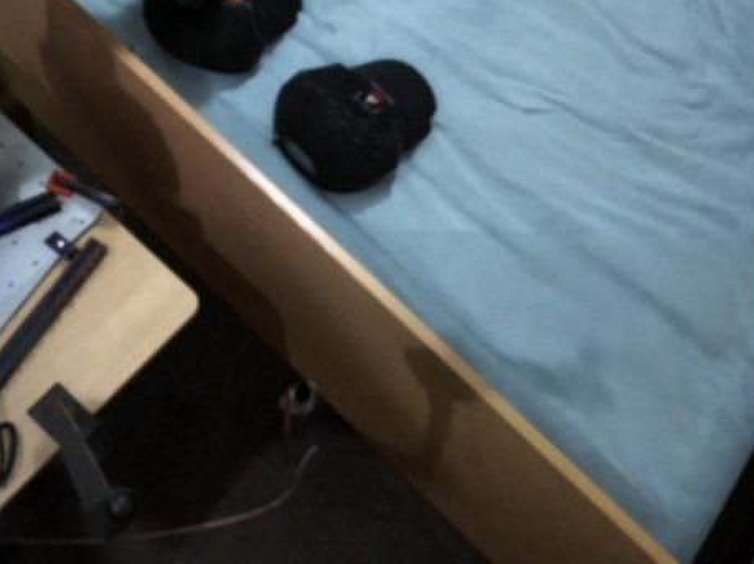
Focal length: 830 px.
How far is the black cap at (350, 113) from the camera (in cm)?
123.2
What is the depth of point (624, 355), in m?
1.186
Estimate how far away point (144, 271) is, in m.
1.116
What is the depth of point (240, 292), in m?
1.500
